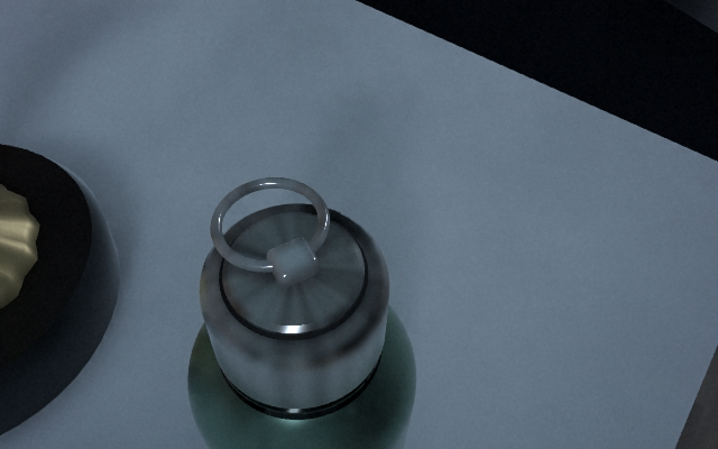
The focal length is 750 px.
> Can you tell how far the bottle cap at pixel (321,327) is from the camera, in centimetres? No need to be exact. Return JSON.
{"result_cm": 16}
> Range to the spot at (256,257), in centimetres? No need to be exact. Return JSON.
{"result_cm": 17}
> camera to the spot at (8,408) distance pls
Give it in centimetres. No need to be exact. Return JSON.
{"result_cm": 27}
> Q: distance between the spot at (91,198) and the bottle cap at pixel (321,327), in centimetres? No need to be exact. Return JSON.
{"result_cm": 19}
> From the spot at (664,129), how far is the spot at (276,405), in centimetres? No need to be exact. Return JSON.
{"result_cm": 65}
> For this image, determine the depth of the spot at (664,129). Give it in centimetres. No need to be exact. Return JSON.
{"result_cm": 73}
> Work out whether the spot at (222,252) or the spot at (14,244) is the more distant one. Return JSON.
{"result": "spot at (14,244)"}
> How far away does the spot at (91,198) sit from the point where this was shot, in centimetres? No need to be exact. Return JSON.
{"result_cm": 31}
